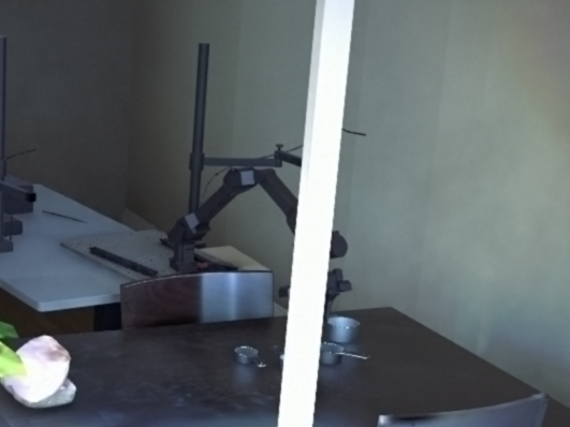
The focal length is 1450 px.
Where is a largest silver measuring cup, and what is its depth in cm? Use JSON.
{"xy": [339, 329], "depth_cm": 376.6}
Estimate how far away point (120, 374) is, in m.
3.450
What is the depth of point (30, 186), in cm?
460.9
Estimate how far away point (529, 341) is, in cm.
468.2
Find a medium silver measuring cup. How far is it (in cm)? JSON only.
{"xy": [336, 353], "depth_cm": 360.6}
